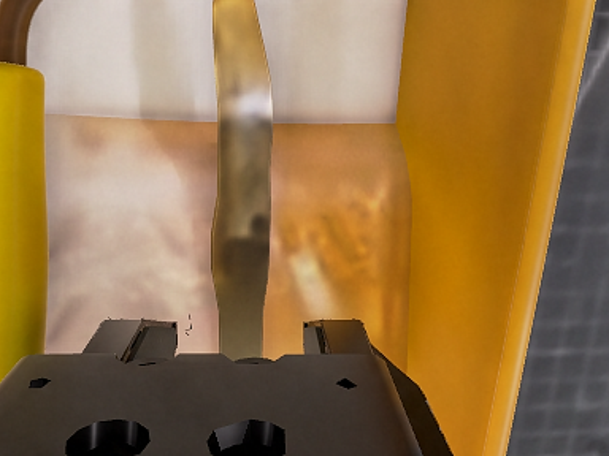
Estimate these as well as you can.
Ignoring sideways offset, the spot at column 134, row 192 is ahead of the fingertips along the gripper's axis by 0.6 cm.
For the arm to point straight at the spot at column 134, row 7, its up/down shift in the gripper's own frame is 7.0 cm up.
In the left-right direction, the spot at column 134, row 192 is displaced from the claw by 2.3 cm left.
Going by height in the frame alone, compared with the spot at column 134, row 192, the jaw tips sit lower.
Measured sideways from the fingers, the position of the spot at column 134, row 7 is 2.3 cm left.
